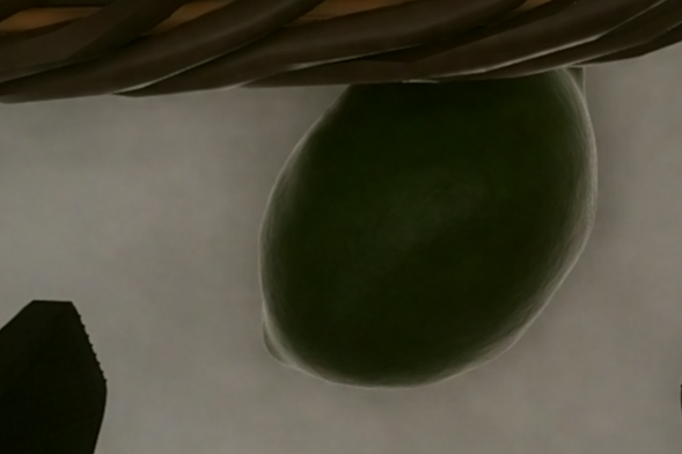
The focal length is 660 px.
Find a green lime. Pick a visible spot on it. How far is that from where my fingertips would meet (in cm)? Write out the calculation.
Where the fingertips would meet: pixel (393, 341), depth: about 10.0 cm
Green lime: pixel (468, 218), depth: about 9.4 cm
Ahead = object depth - fingertip depth = 9.4 - 10.0 = -0.6 cm
Right of the fingertips: about 1.1 cm
Down from the fingertips: about -1.8 cm
Total distance = sqrt(ahead^2 + right^2 + down^2) = sqrt((-0.6)^2 + 1.1^2 + (-1.8)^2) = 2.2 cm
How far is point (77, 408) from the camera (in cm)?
9.4
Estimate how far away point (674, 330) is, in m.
0.155
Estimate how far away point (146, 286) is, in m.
0.179
